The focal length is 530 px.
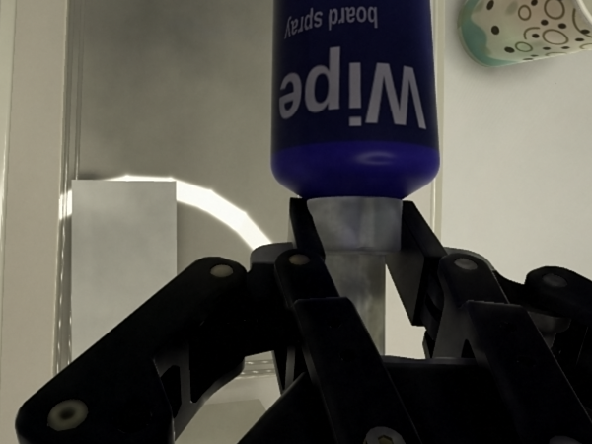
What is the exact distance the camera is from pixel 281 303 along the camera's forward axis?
0.12 m

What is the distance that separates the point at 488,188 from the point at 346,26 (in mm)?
311

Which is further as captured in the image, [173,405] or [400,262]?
[400,262]

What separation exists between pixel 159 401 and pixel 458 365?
0.05 m

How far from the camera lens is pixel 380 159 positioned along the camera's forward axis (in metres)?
0.14

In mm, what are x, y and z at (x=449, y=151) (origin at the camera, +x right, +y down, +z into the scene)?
(115, -54, 411)

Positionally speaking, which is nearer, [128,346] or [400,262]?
[128,346]

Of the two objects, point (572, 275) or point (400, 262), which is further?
point (400, 262)

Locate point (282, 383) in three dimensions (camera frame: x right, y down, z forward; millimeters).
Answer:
(-3, 36, 122)

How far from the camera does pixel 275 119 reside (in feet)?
0.52

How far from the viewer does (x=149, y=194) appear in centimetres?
32.4

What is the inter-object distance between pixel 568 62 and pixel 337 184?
391 mm

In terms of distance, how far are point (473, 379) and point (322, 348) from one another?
0.03m

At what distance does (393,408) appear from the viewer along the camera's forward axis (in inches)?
3.27

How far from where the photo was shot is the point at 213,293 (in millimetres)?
113

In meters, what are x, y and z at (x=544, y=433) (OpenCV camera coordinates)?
(0.035, 0.030, 0.081)

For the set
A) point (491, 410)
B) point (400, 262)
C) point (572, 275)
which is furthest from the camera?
point (400, 262)

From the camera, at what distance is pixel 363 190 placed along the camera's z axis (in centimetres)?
14.9

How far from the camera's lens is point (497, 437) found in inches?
3.46

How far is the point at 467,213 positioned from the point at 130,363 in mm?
363

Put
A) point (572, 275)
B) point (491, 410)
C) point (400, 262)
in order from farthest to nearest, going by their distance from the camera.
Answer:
1. point (400, 262)
2. point (572, 275)
3. point (491, 410)

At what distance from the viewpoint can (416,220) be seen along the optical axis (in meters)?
0.16

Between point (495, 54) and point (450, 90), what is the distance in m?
0.04
